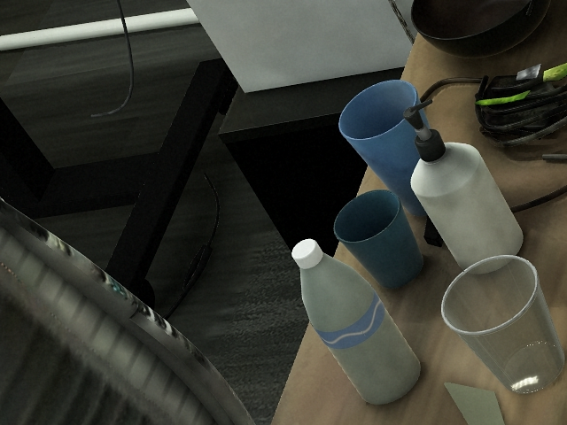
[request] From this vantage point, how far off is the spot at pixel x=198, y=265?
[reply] Measured from the camera, the spot at pixel x=198, y=265 is 3.37 m away.
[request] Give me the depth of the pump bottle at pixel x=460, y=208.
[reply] The depth of the pump bottle at pixel x=460, y=208 is 1.87 m.
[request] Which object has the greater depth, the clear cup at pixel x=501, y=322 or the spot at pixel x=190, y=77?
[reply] Comparing the clear cup at pixel x=501, y=322 with the spot at pixel x=190, y=77, the object at greater depth is the spot at pixel x=190, y=77.
